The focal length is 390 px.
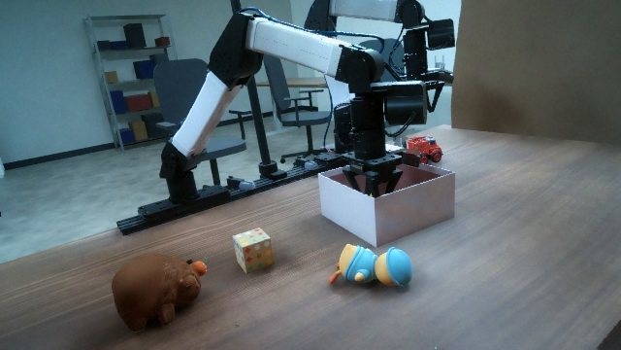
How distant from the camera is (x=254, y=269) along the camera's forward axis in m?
0.630

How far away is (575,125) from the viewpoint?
1146mm

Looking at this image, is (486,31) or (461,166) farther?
(486,31)

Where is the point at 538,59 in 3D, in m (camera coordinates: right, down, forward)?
(0.692, -0.350, 1.181)

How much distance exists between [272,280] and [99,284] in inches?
11.57

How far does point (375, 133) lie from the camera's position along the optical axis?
0.663 m

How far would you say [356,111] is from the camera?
2.165 ft

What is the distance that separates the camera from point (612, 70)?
1.041 meters

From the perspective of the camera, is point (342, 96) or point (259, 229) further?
point (342, 96)

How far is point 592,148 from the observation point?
106.9cm

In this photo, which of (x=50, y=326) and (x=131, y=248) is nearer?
(x=50, y=326)

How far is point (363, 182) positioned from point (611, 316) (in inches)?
19.22

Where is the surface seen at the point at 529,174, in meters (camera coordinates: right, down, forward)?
(0.522, -0.001, 0.926)

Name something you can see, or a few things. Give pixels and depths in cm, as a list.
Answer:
- patterned cube [253, 259]: 62.5 cm
- brown animal toy [135, 304]: 49.8 cm

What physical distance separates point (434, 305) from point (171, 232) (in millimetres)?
550

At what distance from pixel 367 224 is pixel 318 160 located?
48.5 cm

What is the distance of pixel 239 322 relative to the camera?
1.688ft

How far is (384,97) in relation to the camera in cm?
64.1
